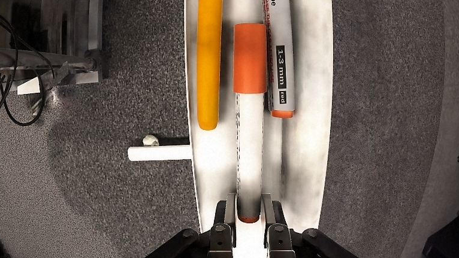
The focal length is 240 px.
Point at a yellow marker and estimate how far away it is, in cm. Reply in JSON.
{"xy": [207, 101], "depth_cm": 14.2}
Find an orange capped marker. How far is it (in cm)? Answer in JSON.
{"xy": [251, 164], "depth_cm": 14.9}
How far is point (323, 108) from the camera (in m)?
0.15
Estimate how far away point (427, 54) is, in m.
1.09
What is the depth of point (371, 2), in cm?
97.4
